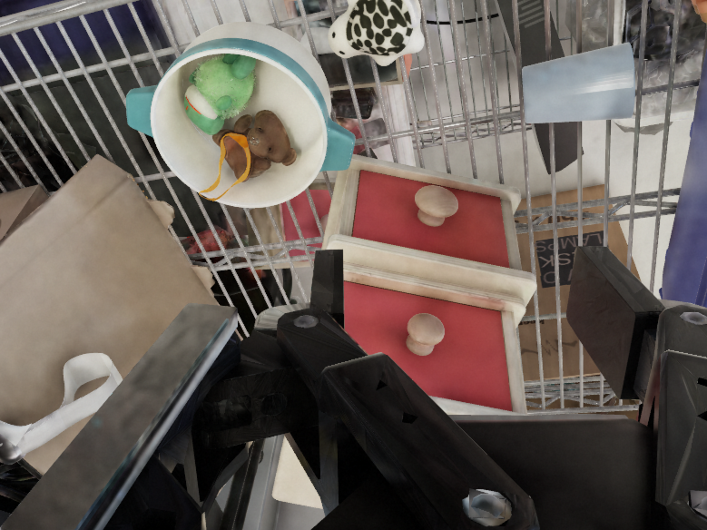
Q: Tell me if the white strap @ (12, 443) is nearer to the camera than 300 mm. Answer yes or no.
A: no
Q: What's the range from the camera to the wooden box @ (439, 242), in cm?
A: Looks like 46.7 cm.
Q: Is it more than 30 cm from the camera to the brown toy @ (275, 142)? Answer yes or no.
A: yes
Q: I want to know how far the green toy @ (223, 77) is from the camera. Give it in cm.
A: Close to 45.3 cm.
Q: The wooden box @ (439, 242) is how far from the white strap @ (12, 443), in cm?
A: approx 34.1 cm
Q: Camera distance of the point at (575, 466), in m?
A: 0.089 m or so.
